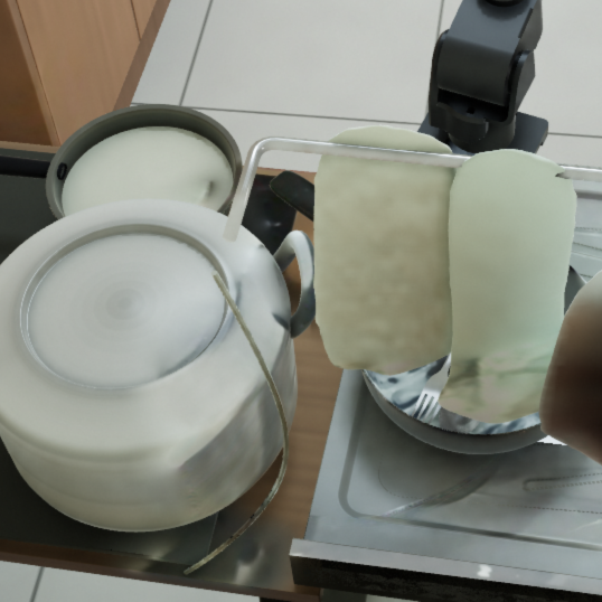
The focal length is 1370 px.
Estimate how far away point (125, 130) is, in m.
1.479
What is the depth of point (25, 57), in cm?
219.6
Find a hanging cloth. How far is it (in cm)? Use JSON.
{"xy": [525, 240], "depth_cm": 91.5}
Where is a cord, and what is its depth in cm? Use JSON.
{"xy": [264, 365], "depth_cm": 94.6}
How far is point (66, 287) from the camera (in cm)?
119.6
